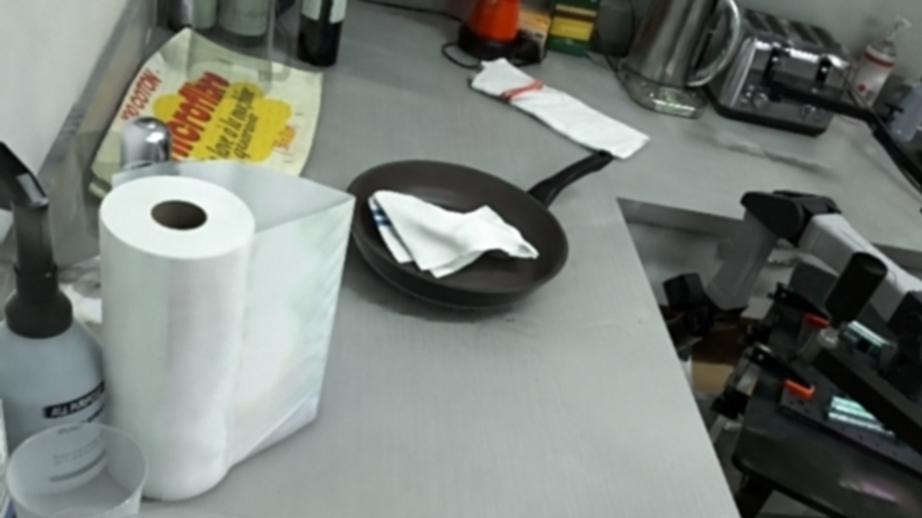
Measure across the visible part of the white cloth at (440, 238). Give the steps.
Physical span ≈ 22.1 cm
Edge pixels: (379, 229), (537, 253)
Span in the image = √((537 − 379)² + (253 − 229)²) = 160 px
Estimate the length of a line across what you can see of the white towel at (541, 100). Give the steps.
Physical span ≈ 33.9 cm
Edge pixels: (480, 68), (636, 151)
Span in the image = √((636 − 480)² + (151 − 68)²) = 177 px
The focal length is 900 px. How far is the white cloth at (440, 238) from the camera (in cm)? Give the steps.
Distance from the camera = focal length × physical span ÷ span in the image = 900 × 22.1 ÷ 160 = 124.3 cm
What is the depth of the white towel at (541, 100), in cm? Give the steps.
Distance from the camera = focal length × physical span ÷ span in the image = 900 × 33.9 ÷ 177 = 172.4 cm
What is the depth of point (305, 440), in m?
0.94
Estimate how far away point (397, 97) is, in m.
1.60
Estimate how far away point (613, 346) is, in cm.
121.7
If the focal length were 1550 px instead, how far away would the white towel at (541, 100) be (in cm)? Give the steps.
Distance from the camera = focal length × physical span ÷ span in the image = 1550 × 33.9 ÷ 177 = 296.9 cm
